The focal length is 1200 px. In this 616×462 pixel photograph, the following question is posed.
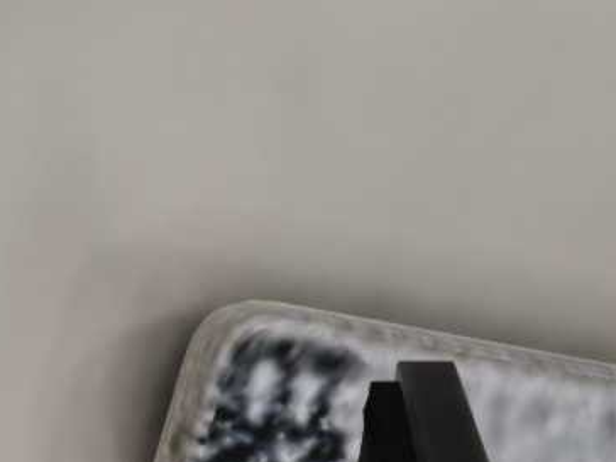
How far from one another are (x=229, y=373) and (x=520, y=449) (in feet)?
0.198

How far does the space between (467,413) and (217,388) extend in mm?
123

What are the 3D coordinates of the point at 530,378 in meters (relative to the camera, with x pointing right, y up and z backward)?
(0.041, -0.027, -0.228)

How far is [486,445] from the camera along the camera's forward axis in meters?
0.225

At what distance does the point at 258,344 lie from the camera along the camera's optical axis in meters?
0.204

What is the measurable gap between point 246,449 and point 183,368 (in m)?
0.021

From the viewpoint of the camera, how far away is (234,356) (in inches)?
7.98

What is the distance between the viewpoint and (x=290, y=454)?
0.209m

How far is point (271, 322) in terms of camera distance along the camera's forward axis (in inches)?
8.08

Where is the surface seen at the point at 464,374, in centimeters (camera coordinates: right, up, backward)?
(2.8, -2.6, -22.2)

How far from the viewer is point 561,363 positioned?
0.231 m

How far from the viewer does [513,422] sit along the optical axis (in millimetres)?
227

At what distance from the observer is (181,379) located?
21.5cm

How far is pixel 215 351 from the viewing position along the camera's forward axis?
0.673 ft

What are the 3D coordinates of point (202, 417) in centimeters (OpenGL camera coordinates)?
(-1.8, -3.1, -20.3)
